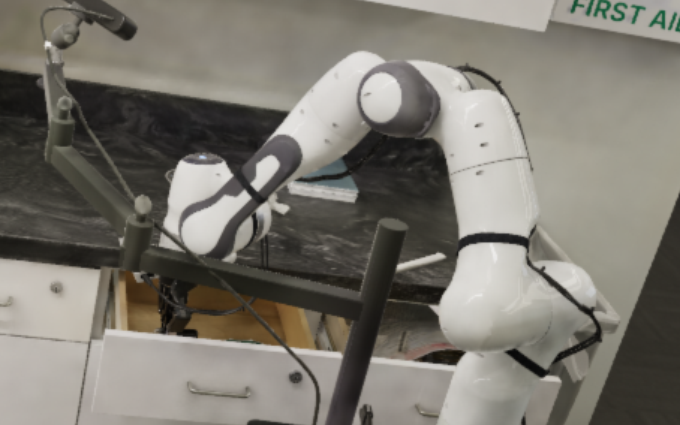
Does the point at (309, 83) fall at a range of less than 4 ft from the camera?
Answer: no
camera to the kitchen drawer at (20, 304) longer than camera to the point at (643, 8)?
Answer: no
Say how much deeper the point at (301, 222) sits than the point at (521, 344). Give it in feet. Just the number.
Answer: 2.6
At what distance from the camera does the point at (388, 386) appear? Give it in feet. Just the number.
Answer: 6.4
Tell me the distance between the camera and the point at (483, 389). Give it in feet. Just the number.
Answer: 5.0
what's the real distance the point at (301, 222) to the kitchen drawer at (20, 304)
Give it in feet. Just the number.
Answer: 2.0
